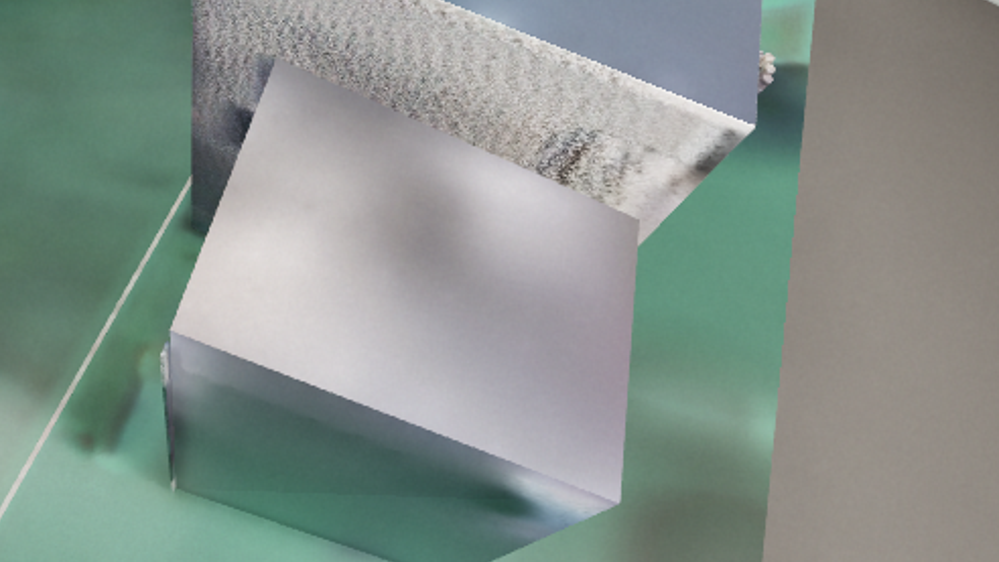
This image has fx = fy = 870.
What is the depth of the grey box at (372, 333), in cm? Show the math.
Real size ≈ 23.9 cm
Endpoints: (195, 264), (625, 432)
Size in pixels = √((625 - 195)² + (432 - 264)²) = 462 px
Distance = focal length · real size / size in pixels = 870 · 23.9 / 462 = 45.0 cm
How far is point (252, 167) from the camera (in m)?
0.477
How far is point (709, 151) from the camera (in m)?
0.538
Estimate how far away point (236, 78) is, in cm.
61.0
